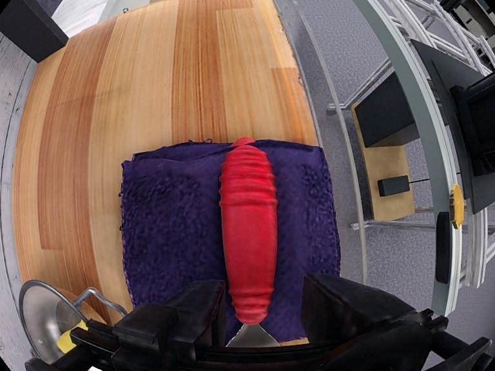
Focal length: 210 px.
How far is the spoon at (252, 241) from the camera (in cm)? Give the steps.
Real size: about 2.1 cm
Endpoints: (223, 243), (277, 240)
Apparent size = sqrt((277 - 223)^2 + (243 - 240)^2) = 54 px
Distance from the camera = focal length * real size / apparent size = 210 * 2.1 / 54 = 8.2 cm
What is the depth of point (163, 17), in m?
0.118
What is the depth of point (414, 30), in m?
0.143
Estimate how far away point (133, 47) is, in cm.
11.4
